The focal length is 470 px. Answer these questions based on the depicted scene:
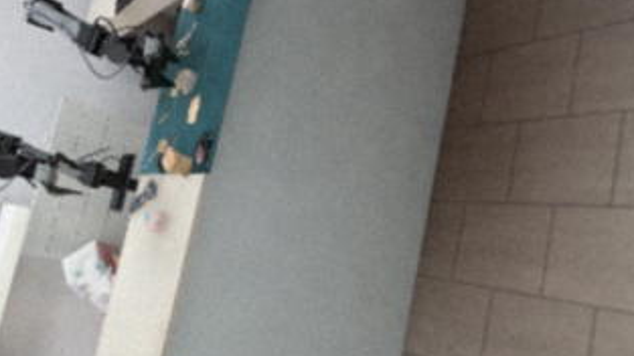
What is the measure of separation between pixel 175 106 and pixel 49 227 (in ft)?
3.874

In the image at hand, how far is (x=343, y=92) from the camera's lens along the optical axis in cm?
162.4

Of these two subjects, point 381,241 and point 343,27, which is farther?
point 381,241

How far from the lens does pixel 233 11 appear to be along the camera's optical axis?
4.443ft

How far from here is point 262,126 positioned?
4.543 ft

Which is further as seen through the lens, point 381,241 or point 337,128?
point 381,241

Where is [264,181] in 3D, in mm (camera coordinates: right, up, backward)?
(-158, -9, -1388)

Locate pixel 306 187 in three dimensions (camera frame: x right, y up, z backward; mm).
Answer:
(-37, -29, -1507)

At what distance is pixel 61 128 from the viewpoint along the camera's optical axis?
2.198 m

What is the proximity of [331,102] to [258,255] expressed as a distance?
22.15 inches

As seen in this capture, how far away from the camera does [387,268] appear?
179.2 centimetres

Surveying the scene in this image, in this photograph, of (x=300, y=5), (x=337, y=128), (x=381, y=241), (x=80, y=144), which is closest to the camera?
(x=300, y=5)

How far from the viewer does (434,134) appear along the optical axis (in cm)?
199.4

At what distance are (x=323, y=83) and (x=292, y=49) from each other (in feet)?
0.512

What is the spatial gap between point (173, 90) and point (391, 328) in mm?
1175

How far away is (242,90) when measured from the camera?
133.6 centimetres

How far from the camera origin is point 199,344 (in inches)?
48.36
